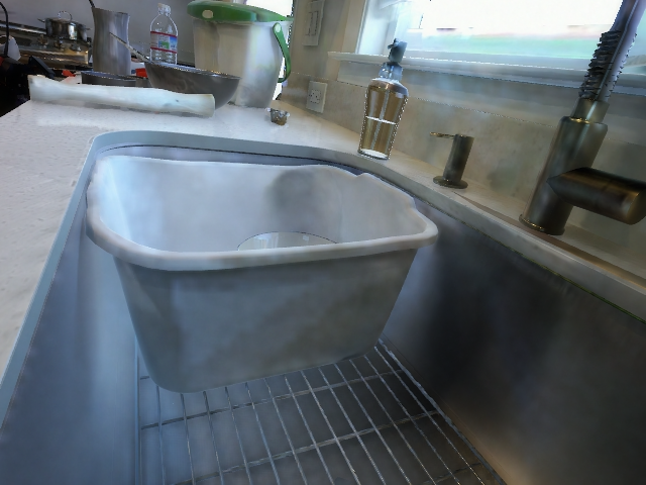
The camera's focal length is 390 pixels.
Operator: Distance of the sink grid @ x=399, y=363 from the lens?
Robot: 525mm.
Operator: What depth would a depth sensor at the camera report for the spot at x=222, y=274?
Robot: 344mm.
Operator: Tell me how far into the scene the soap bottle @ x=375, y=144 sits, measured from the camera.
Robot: 643mm.
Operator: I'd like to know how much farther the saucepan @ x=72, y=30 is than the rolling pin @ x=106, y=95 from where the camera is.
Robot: 1590mm.
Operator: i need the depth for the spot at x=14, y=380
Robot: 146mm.
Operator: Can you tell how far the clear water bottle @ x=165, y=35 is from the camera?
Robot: 952mm.
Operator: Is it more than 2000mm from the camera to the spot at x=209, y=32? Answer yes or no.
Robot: No.
